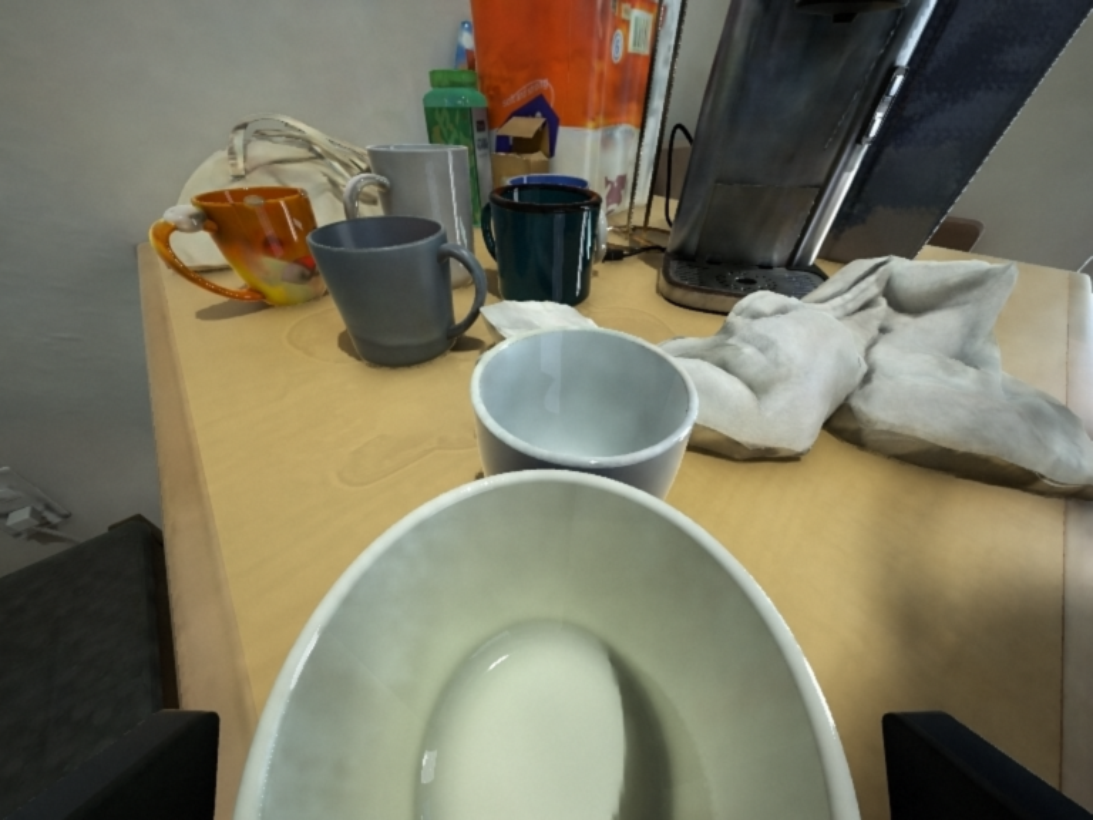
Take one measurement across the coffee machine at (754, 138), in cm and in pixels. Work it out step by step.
True span ≈ 15.6 cm
Edge pixels: (697, 122), (857, 168)
Apparent span = sqrt((857 - 697)^2 + (168 - 122)^2) = 166 px
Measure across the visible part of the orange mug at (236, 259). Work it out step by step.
True span ≈ 10.7 cm
Edge pixels: (231, 189), (240, 300)
Apparent span = sqrt((240 - 231)^2 + (300 - 189)^2) = 111 px
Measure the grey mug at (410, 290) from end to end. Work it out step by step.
True span ≈ 11.7 cm
Edge pixels: (375, 216), (441, 355)
Apparent span = sqrt((441 - 375)^2 + (355 - 216)^2) = 154 px
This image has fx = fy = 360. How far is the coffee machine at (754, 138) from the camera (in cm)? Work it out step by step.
Distance from the camera = focal length * true span / apparent span = 360 * 15.6 / 166 = 33.8 cm
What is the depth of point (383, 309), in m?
0.239
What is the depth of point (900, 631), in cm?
14.0
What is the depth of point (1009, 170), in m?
0.901
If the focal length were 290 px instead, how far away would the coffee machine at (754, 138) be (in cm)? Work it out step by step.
Distance from the camera = focal length * true span / apparent span = 290 * 15.6 / 166 = 27.3 cm
